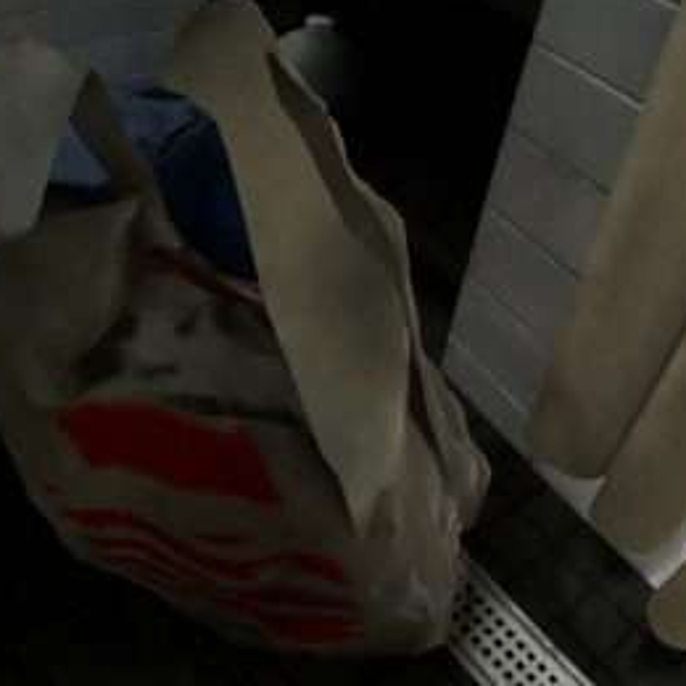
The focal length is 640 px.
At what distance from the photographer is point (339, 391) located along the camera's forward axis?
0.30 meters

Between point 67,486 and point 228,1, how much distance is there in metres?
0.23

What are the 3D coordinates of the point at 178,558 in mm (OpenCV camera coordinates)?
(-95, 115, 337)

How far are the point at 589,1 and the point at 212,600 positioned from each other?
466 mm

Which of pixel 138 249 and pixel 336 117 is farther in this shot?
pixel 336 117

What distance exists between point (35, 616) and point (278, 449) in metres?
0.21

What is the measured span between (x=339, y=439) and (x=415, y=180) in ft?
1.77

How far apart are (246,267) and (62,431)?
1.531 ft

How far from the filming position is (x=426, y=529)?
38.9cm

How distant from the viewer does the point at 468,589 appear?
1.608 ft

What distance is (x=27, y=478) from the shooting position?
0.30 m

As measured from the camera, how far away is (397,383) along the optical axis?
29.7cm

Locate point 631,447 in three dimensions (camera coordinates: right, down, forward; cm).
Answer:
(19.4, 7.1, 40.0)

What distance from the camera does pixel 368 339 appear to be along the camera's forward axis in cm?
28.7

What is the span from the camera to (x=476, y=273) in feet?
1.87

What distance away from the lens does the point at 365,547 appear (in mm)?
356

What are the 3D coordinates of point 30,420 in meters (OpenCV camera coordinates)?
(-0.151, 0.034, 0.283)

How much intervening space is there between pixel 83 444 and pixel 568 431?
34.6 cm

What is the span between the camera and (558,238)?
1.540 ft

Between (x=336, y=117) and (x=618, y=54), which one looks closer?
(x=618, y=54)
